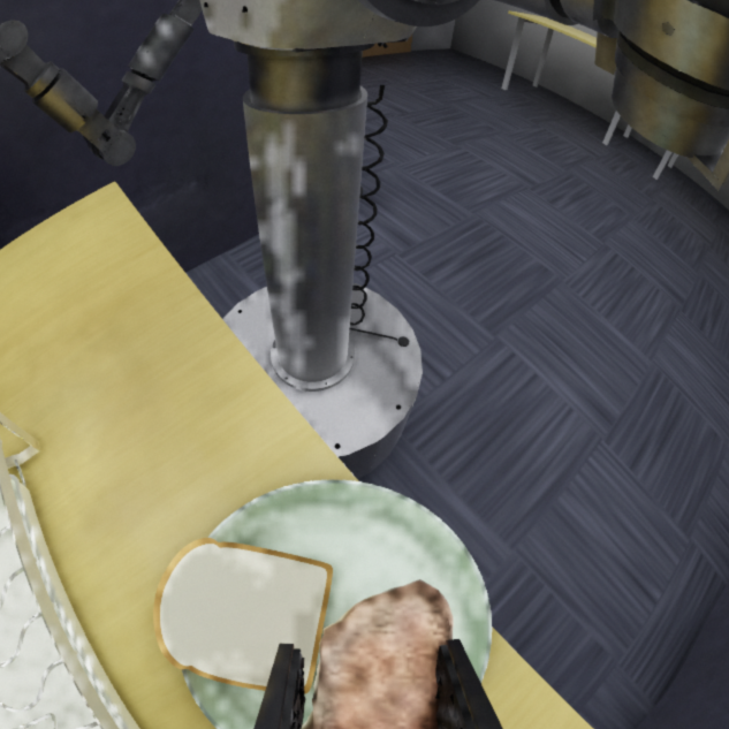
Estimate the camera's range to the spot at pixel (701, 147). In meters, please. Measured from the camera, the spot at pixel (701, 147) is 0.162 meters away.
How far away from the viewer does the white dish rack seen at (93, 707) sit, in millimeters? The estimated depth of the white dish rack seen at (93, 707) from the camera is 139 millimeters.
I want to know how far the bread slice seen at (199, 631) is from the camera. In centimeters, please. The estimated depth of the bread slice seen at (199, 631) from the camera is 21.0 centimeters.
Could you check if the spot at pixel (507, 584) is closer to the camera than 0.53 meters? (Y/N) N
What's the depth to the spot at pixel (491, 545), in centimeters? From the viewpoint of this photo, the spot at pixel (491, 545) is 99.1 centimeters away.
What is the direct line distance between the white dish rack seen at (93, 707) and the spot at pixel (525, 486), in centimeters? The white dish rack seen at (93, 707) and the spot at pixel (525, 486) are 114.0 centimeters apart.
